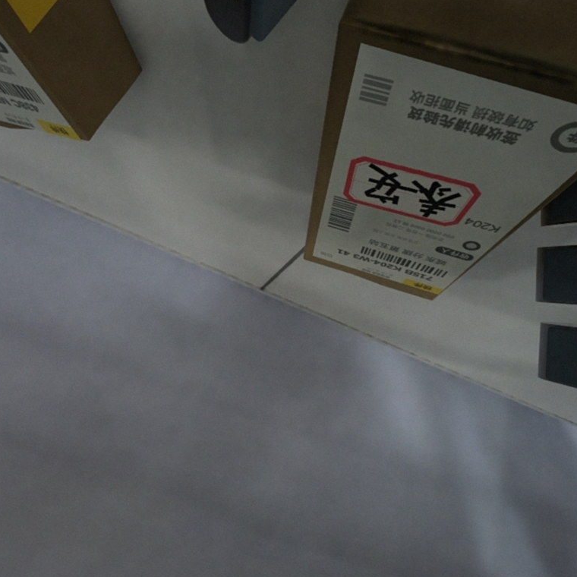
Is it pixel (93, 50) or pixel (443, 65) that's closer to the camera? Answer: pixel (443, 65)
Which is at a greater distance from the camera, pixel (399, 228) or pixel (368, 154)? Answer: pixel (399, 228)
Need depth of pixel (487, 208) from the camera. Answer in m. Answer: 0.14 m
